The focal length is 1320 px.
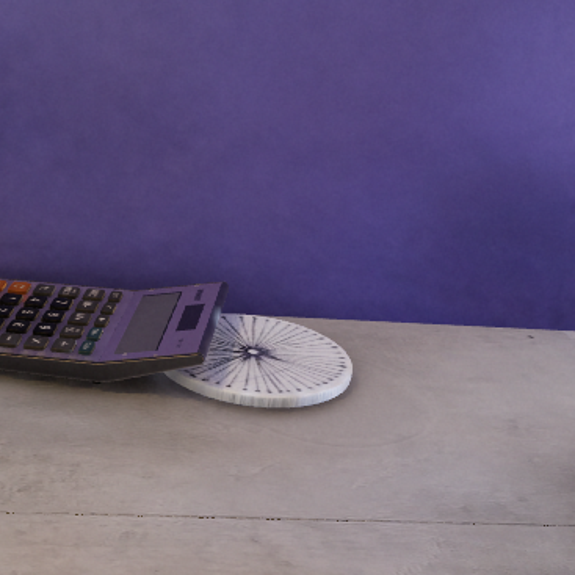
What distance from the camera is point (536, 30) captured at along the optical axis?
2.493 feet

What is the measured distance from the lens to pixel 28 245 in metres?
0.742

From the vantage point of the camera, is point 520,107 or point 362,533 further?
point 520,107

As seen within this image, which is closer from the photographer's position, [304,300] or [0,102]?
[0,102]

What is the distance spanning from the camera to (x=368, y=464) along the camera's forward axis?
1.996ft

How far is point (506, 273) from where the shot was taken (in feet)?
2.676

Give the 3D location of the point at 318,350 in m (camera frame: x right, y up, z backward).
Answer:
(0.017, -0.034, -0.704)

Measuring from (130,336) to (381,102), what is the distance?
207 mm

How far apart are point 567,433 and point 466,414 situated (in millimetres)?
51

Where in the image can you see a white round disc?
(240, 359)

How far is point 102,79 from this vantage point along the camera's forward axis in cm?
71.5

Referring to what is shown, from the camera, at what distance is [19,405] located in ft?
2.020

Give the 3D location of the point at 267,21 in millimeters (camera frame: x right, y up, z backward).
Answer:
(-11, 144, -724)

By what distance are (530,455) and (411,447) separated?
59 millimetres

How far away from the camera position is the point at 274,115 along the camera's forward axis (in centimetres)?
74.5

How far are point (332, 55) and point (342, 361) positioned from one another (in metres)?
0.172

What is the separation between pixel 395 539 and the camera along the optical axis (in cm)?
54.9
